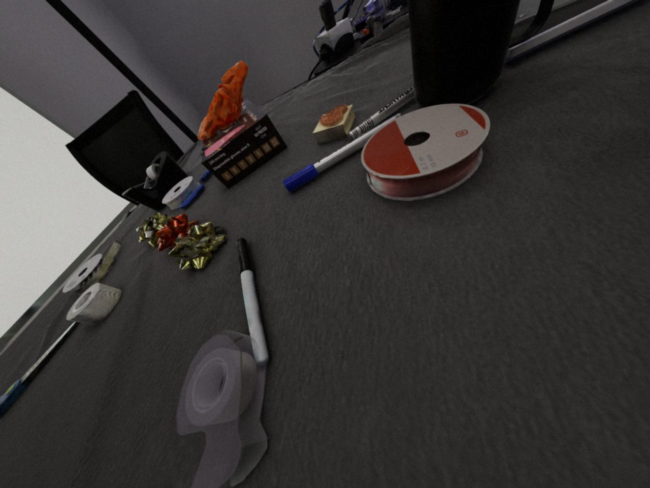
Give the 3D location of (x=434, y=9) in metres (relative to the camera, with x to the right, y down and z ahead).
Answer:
(0.087, -0.185, 0.153)

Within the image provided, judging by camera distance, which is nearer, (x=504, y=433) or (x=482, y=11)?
(x=504, y=433)

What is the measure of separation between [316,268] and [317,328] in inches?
1.95

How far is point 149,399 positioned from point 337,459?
17.4 cm

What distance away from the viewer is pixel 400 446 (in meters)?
0.090

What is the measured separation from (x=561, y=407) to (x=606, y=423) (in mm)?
11

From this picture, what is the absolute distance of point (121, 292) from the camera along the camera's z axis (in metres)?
0.301

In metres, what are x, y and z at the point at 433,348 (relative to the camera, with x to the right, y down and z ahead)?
(0.059, 0.057, 0.105)

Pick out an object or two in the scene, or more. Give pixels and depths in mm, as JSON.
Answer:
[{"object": "wooden block", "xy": [340, 117], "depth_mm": 265}, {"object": "ribbon spool", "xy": [440, 162], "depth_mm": 141}, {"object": "clear tape roll", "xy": [223, 379], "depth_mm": 121}, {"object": "gold bow", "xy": [205, 243], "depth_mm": 234}]

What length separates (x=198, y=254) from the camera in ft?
0.831

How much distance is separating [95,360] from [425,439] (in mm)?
352

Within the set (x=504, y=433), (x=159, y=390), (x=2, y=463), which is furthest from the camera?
(x=2, y=463)

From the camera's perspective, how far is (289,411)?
11.7 centimetres

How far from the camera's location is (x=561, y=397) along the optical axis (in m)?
0.079

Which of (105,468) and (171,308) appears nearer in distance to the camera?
(105,468)

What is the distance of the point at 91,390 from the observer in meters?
0.200

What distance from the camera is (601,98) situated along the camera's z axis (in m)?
0.142

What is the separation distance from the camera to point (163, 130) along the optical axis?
2.690 feet
